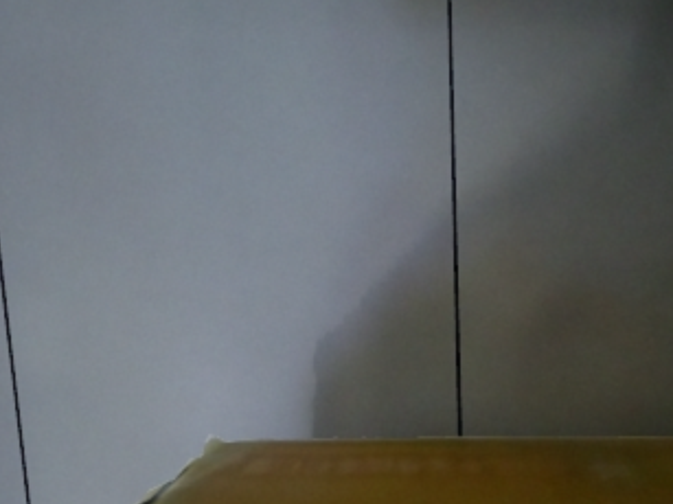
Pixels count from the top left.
Prompt: how far apart the spot at pixel column 233, row 461 and the spot at pixel column 619, row 498
Answer in m. Just the number.
Response: 0.167

Prompt: What depth does the camera see the spot at pixel column 619, row 498 at (m)? Just the number.
Response: 0.130

Prompt: How far does the camera sit from the spot at pixel column 457, row 496 (m)? Just the number.
Response: 0.136

Prompt: Would the spot at pixel column 584, row 450 be more than 0.3m from the camera in this shot? Reply YES or NO.
Response: NO

Prompt: Compute the norm of the vector from the spot at pixel column 457, row 496 to the spot at pixel column 371, row 465. Answer in m. Just the number.
Response: 0.043

